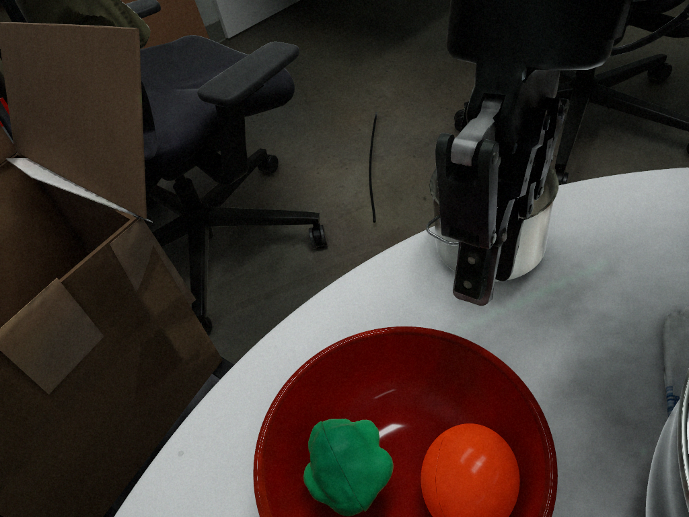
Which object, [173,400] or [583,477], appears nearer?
[583,477]

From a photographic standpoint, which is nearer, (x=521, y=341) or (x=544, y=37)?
(x=544, y=37)

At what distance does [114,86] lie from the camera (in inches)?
18.43

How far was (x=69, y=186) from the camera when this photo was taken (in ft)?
1.76

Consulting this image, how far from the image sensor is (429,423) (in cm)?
34.6

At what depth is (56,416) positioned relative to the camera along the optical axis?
1.562 ft

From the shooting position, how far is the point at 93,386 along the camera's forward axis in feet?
1.65

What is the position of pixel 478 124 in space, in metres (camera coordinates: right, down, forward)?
(0.057, -0.057, 0.230)

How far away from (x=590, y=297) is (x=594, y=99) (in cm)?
140.9

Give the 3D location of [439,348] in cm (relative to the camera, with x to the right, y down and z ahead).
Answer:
(6.0, 5.6, 33.7)

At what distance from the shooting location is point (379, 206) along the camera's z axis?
1.57 metres

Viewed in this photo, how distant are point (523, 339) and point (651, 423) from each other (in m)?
0.09

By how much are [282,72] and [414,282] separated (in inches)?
36.68

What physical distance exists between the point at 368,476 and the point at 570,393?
0.504 feet

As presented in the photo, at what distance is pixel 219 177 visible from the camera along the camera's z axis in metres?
1.20

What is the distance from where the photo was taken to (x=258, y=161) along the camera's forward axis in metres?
1.68
